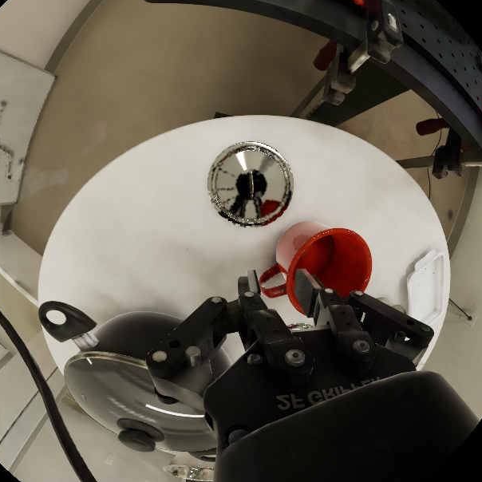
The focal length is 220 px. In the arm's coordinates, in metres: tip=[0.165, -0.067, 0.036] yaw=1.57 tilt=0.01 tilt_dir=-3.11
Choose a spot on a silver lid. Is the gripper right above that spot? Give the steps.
Silver lid: at (261, 174)
Where the gripper would land: (259, 244)
Offset right in the picture ≈ 0.001 m
Offset up in the picture ≈ 0.083 m
Picture right, in the arm's axes = (cos(yaw), sin(yaw)) = (cos(1.57), sin(1.57)) = (0.001, 1.000)
Picture up, in the arm's axes = (-sin(yaw), cos(yaw)) = (-1.000, 0.001)
Move = offset right × picture right + offset up × picture up = 0.001 × (0.001, 1.000) + 0.083 × (-1.000, 0.001) = (-0.083, 0.001) m
New position = tip + move = (0.165, -0.067) + (-0.083, 0.001) = (0.082, -0.066) m
Distance to move = √((-0.083)² + 0.001²) = 0.083 m
Lined up (within 0.02 m)? 0.083 ≥ 0.02, so no
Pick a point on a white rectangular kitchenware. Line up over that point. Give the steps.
White rectangular kitchenware: at (428, 300)
Where the gripper would land: (259, 244)
Offset right in the picture ≈ 0.346 m
Offset up in the picture ≈ -0.115 m
Picture right, in the arm's axes = (cos(yaw), sin(yaw)) = (cos(1.57), sin(1.57)) = (0.001, 1.000)
Picture up, in the arm's axes = (-sin(yaw), cos(yaw)) = (-1.000, 0.001)
Move = offset right × picture right + offset up × picture up = 0.346 × (0.001, 1.000) + (-0.115) × (-1.000, 0.001) = (0.115, 0.346) m
New position = tip + move = (0.165, -0.067) + (0.115, 0.346) = (0.280, 0.279) m
Distance to move = √(0.115² + 0.346²) = 0.365 m
Lined up already (within 0.02 m)? 0.365 ≥ 0.02, so no
